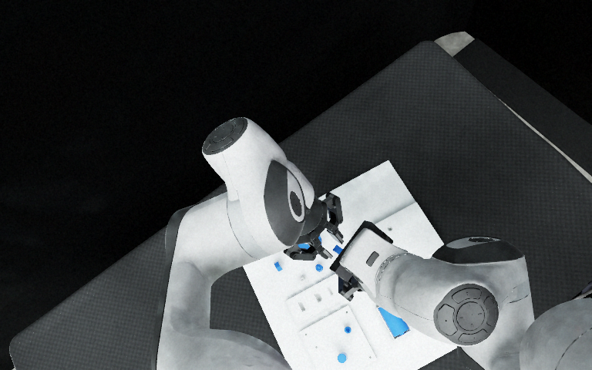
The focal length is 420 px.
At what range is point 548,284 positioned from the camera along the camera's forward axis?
0.79 metres

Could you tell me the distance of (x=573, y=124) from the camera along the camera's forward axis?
5.432ft

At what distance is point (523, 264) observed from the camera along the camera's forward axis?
1.683 feet

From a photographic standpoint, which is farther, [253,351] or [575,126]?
[575,126]

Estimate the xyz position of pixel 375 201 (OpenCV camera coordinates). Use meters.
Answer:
(0.167, 0.035, 0.887)

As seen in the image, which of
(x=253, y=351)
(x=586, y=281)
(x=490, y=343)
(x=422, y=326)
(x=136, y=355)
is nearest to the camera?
(x=253, y=351)

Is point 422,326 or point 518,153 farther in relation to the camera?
point 518,153

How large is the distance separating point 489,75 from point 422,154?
1099 mm

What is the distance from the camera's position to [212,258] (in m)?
0.51

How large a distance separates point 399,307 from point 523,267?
0.16m

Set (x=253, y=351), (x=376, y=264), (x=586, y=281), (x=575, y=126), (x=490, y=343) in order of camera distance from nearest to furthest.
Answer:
(x=253, y=351)
(x=490, y=343)
(x=376, y=264)
(x=586, y=281)
(x=575, y=126)

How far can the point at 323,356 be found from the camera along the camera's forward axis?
2.625 feet

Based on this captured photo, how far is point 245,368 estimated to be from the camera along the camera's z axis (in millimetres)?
318

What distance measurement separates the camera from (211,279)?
0.52 metres

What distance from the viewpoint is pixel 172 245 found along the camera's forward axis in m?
0.51

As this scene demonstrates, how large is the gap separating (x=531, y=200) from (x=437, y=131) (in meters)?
0.23

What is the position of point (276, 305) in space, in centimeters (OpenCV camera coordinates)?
(-4.0, 24.5, 85.1)

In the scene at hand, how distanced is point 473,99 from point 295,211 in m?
0.62

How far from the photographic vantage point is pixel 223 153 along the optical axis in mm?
505

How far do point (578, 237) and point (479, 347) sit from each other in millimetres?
441

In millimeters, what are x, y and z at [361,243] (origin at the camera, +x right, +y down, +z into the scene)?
(90, 81, 582)

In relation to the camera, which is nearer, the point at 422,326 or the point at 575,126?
the point at 422,326

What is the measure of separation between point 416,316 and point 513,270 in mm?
133
